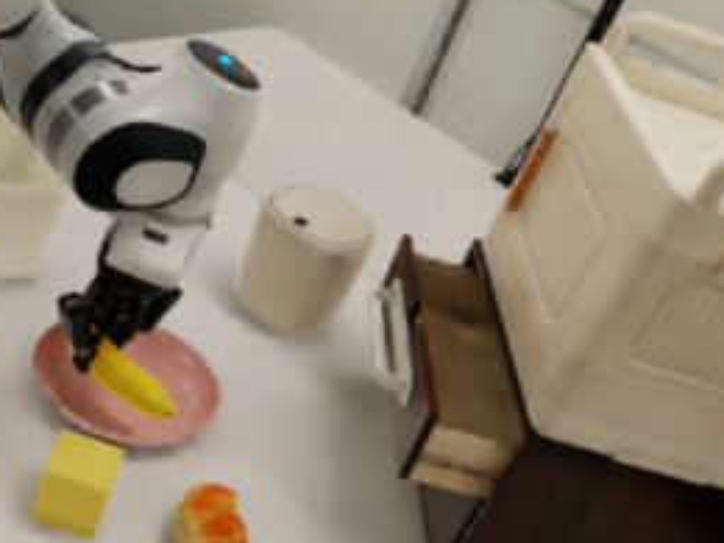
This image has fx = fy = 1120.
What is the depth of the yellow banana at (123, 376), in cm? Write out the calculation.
Physical size: about 9.8 cm
Edge pixels: (97, 354), (172, 419)
Apparent size = sqrt((172 - 97)^2 + (419 - 354)^2) = 99 px
Depth = focal length * physical size / apparent size = 1120 * 9.8 / 99 = 110.9 cm
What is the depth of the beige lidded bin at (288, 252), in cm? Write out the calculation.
Physical size: about 18.1 cm
Edge pixels: (267, 325), (332, 195)
Apparent size = sqrt((332 - 267)^2 + (325 - 195)^2) = 145 px
Depth = focal length * physical size / apparent size = 1120 * 18.1 / 145 = 139.8 cm
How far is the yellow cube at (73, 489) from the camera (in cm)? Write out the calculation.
Physical size: about 8.3 cm
Edge pixels: (59, 529), (91, 440)
Apparent size = sqrt((91 - 59)^2 + (529 - 440)^2) = 95 px
Depth = focal length * physical size / apparent size = 1120 * 8.3 / 95 = 97.9 cm
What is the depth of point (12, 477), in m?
1.033
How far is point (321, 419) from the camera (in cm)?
126.2
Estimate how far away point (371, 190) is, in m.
1.790
